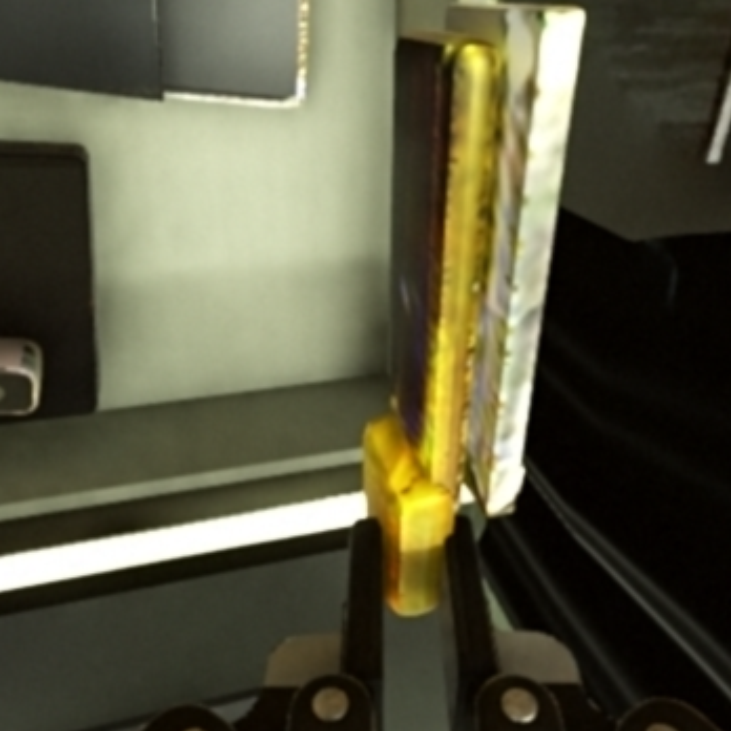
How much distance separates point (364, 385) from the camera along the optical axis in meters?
0.311

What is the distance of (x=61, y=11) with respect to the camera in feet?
0.673

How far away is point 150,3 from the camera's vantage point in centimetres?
21.0

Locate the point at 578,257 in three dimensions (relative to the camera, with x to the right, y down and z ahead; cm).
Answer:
(33.7, -16.2, 102.1)

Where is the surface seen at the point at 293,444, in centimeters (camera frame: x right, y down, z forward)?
(-2.9, 3.5, 26.8)

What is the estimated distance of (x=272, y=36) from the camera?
0.749 feet

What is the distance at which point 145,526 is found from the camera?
0.235m

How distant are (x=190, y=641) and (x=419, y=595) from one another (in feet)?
1.125

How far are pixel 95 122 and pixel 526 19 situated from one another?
0.665 feet

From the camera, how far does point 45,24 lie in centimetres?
20.5

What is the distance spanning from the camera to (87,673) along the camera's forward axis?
0.403m

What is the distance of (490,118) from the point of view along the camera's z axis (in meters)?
0.088

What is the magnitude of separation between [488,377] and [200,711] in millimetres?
66

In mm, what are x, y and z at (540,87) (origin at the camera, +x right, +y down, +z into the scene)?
(22, -33, 81)

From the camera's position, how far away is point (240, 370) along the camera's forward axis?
30.1cm
